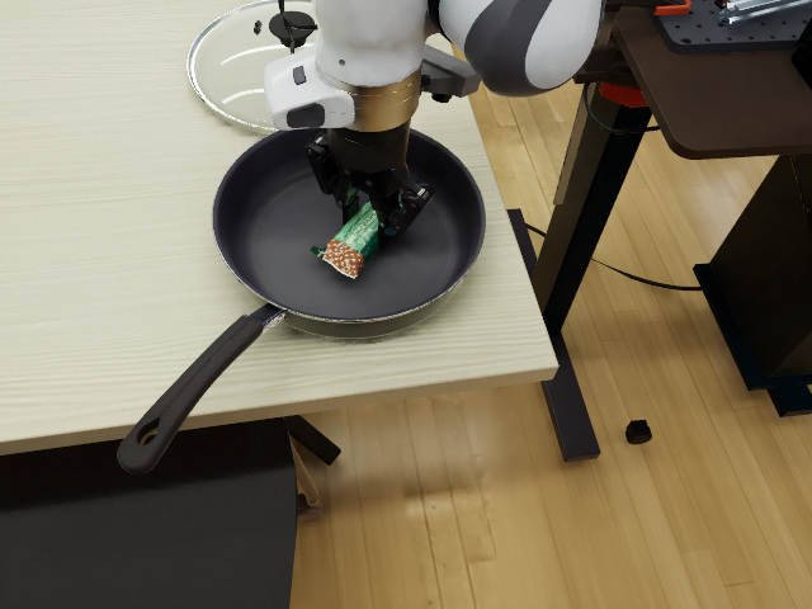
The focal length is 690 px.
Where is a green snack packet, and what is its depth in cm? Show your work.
Pixel: (350, 245)
Edge pixels: (341, 227), (369, 259)
Span in pixels = sqrt((369 - 341)^2 + (259 - 227)^2) = 43 px
Real span: about 4.5 cm
Depth = focal length * real span / span in pixels = 690 * 4.5 / 43 = 72.2 cm
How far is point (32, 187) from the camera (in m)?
0.779
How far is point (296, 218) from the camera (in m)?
0.769
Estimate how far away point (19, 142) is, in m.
0.816
